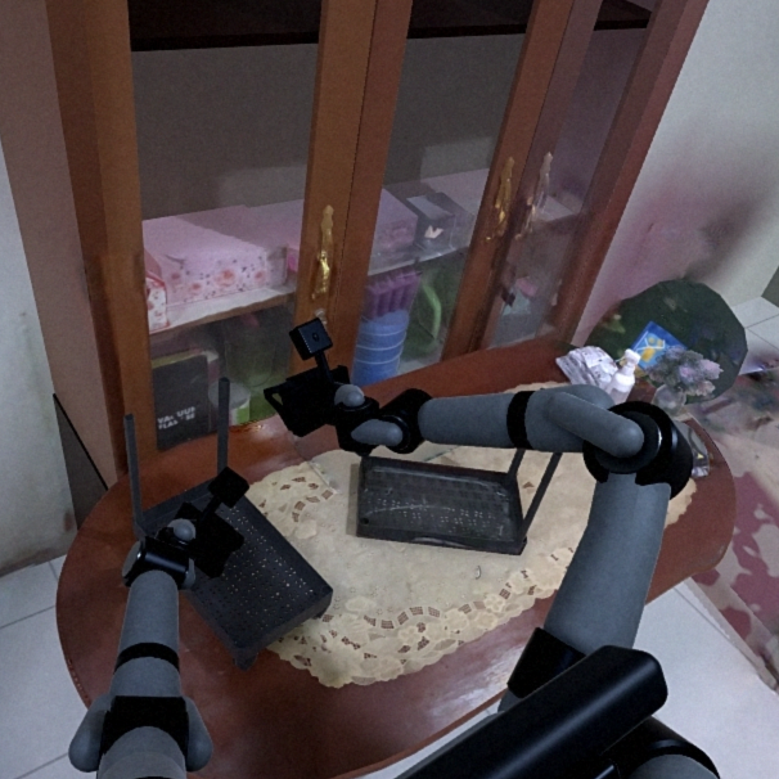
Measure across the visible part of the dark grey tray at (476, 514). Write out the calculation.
Actual span ≈ 29.1 cm
Edges: (357, 495), (522, 514)
Span in the image = √((522 - 357)² + (514 - 495)²) = 166 px
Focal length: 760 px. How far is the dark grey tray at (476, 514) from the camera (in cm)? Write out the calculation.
Depth = focal length · actual span / span in the image = 760 · 29.1 / 166 = 133.2 cm
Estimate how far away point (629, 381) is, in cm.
150.5
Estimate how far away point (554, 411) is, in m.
0.743
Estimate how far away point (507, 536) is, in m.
1.301
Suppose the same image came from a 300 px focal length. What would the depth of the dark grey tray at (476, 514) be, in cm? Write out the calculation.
Depth = focal length · actual span / span in the image = 300 · 29.1 / 166 = 52.6 cm
